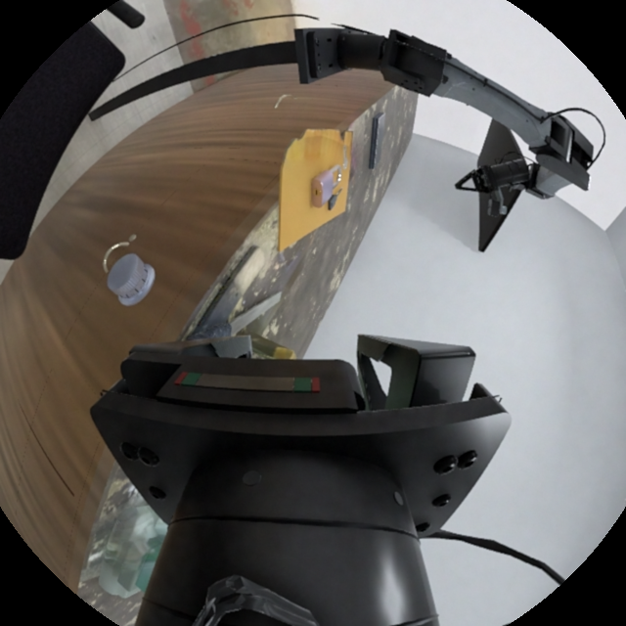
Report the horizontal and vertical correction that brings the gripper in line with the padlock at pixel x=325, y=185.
2.4 cm to the right and 14.1 cm up
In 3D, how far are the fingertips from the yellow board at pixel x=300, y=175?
28.6 cm
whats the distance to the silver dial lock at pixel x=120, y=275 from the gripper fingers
25.0 cm
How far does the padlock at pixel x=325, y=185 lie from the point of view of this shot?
36.8 cm
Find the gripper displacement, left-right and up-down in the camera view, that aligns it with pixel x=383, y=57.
9.8 cm to the right and 32.0 cm up
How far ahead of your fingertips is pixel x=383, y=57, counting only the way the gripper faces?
16.6 cm
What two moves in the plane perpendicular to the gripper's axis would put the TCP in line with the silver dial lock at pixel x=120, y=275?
22.3 cm to the left and 3.2 cm up
